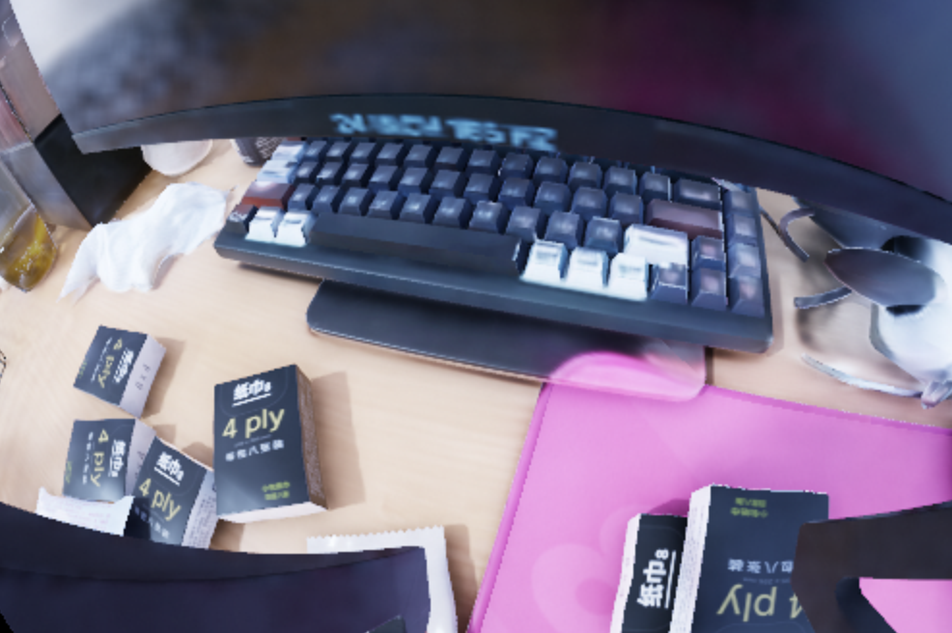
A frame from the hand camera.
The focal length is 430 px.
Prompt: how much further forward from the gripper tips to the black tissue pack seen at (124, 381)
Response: 9.2 centimeters.

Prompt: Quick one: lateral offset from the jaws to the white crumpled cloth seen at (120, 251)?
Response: 32.1 centimeters to the left.

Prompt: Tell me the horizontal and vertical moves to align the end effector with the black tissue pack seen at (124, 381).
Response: 24.5 centimeters to the left; 1.3 centimeters up.

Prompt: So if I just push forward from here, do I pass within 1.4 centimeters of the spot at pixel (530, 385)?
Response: No.

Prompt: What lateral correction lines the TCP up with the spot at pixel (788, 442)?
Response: 9.7 centimeters to the right.

